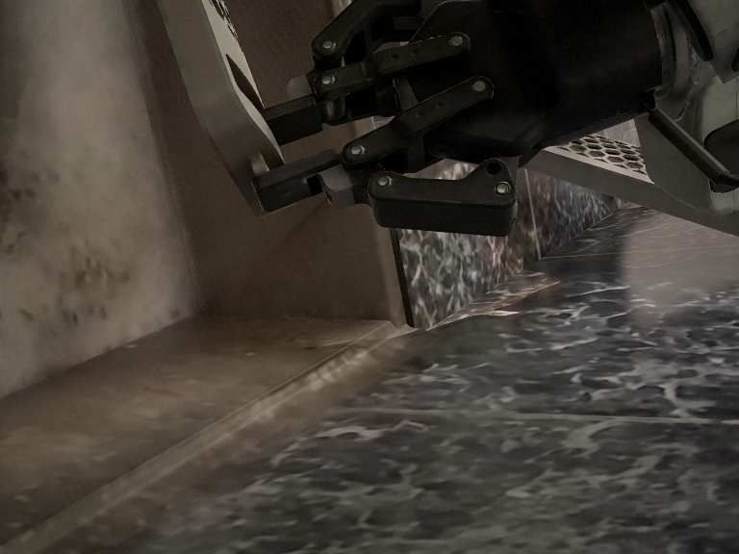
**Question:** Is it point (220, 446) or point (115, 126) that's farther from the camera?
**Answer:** point (115, 126)

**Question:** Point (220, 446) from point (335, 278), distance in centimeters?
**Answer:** 18.7

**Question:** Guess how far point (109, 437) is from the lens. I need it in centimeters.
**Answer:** 49.1

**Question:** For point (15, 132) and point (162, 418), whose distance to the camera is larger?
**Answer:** point (15, 132)

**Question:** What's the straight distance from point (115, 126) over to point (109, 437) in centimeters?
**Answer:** 24.8

